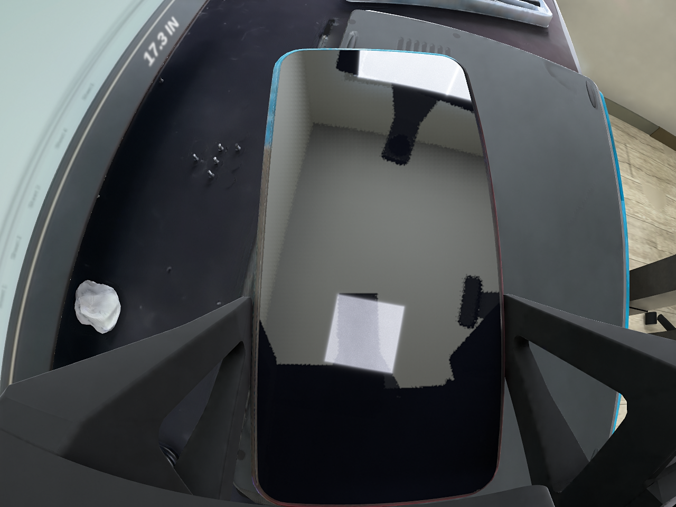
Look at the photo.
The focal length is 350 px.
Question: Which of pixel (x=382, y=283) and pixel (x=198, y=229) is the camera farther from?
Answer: pixel (x=198, y=229)

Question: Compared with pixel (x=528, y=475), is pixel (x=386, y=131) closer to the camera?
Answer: yes

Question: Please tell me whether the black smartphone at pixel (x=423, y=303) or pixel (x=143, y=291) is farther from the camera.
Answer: pixel (x=143, y=291)

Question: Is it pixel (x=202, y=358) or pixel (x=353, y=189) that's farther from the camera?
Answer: pixel (x=353, y=189)

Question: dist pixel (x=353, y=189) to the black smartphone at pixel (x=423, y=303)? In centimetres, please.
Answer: 4.1 cm

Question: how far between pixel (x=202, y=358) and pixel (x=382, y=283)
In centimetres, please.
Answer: 5.6 cm

